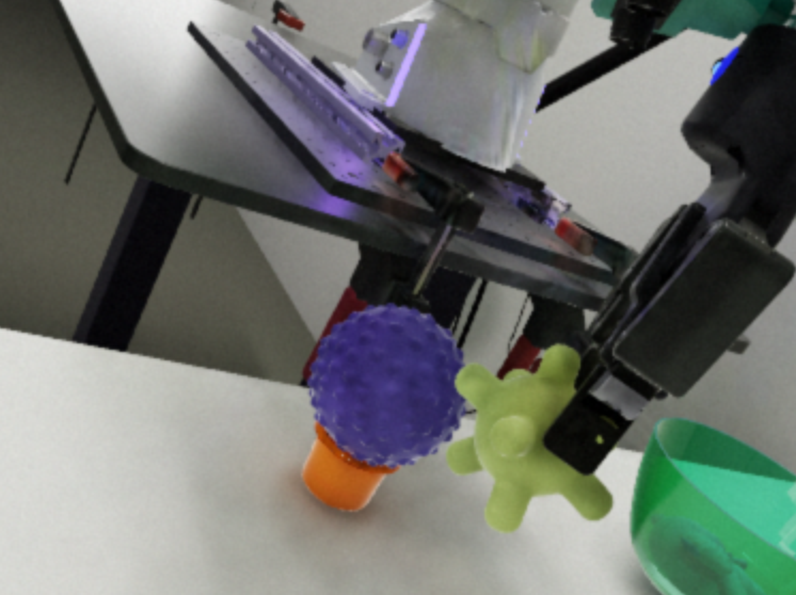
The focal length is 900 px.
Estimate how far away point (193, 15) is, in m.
1.122
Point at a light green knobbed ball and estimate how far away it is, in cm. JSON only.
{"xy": [508, 429], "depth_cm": 32.8}
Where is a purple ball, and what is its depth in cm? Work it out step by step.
Location: (378, 410)
Edge pixels: (382, 307), (391, 468)
Apparent span = sqrt((391 - 382)**2 + (468 - 307)**2) = 161 px
Physical span ~ 8.3 cm
Distance from the camera = focal length * physical span / apparent span = 900 * 8.3 / 161 = 46.4 cm
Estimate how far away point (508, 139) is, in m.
0.785
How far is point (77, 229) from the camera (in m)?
2.185
